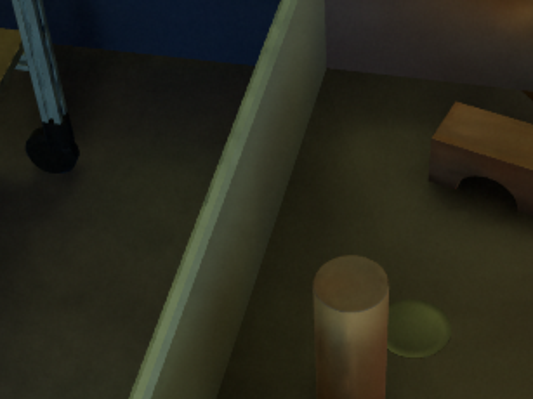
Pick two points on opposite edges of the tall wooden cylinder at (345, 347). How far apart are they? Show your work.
Real size ≈ 2.9 cm
Opposite edges: (314, 347), (386, 347)
Apparent size = 386 − 314 = 72 px
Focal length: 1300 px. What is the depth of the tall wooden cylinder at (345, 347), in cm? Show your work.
Distance = focal length × real size ÷ apparent size = 1300 × 2.9 ÷ 72 = 52.4 cm
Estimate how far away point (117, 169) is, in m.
1.32
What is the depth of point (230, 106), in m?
1.35
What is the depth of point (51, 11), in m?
1.41
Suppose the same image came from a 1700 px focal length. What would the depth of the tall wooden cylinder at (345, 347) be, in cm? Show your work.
Distance = focal length × real size ÷ apparent size = 1700 × 2.9 ÷ 72 = 68.5 cm
